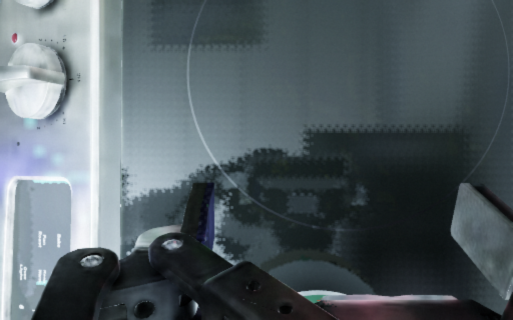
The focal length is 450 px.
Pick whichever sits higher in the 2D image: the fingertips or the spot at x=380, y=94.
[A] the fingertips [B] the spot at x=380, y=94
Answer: [B]
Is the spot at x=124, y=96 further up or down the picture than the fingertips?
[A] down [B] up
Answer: [B]
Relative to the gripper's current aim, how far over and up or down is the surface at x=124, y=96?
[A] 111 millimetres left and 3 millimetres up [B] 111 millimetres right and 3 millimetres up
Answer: [A]
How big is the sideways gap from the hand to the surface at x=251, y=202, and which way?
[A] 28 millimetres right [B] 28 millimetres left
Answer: [B]
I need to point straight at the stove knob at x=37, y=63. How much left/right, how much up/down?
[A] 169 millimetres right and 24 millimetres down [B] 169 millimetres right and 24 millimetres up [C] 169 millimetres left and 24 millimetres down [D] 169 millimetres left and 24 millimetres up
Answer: [D]
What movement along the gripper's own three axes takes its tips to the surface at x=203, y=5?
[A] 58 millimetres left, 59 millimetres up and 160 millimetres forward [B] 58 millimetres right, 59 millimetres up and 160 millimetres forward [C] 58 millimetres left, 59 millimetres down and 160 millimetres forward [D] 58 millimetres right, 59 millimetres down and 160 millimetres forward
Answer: [A]
